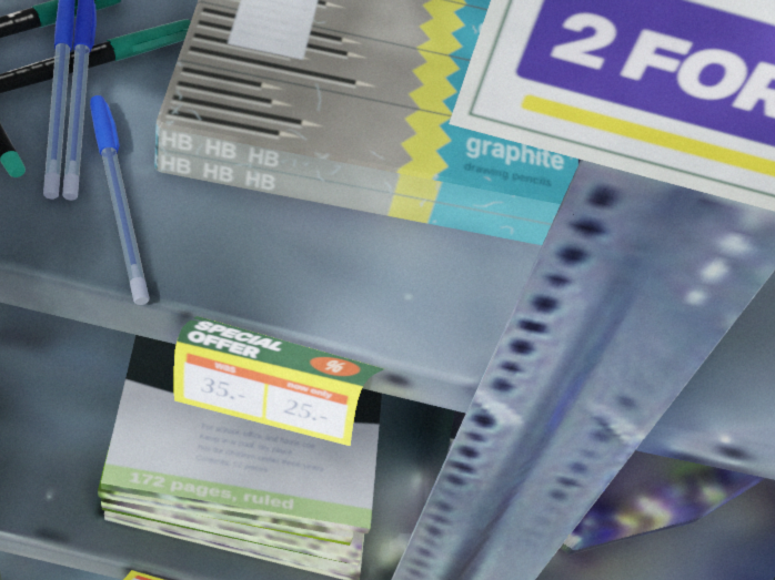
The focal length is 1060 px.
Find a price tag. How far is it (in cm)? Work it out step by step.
Position in the image: (258, 370)
Edges: (174, 355), (356, 404)
Span in the image = sqrt((356 - 174)^2 + (404 - 355)^2) = 188 px
Physical span ≈ 9.8 cm
Depth = focal length * physical span / span in the image = 1060 * 9.8 / 188 = 55.3 cm
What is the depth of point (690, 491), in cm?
95.1
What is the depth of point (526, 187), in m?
0.57
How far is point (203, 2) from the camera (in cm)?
60.5
